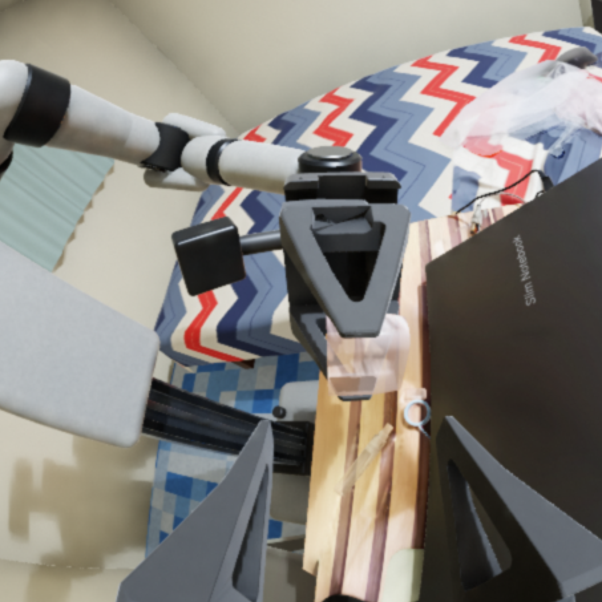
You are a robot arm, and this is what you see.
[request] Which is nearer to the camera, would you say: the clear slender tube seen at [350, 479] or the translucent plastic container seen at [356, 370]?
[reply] the translucent plastic container
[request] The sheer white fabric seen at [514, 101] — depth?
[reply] 695 millimetres
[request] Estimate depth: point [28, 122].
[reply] 241 millimetres
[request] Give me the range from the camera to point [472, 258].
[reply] 291 millimetres
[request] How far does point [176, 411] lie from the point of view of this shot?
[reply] 566 millimetres
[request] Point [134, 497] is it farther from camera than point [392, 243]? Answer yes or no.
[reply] yes
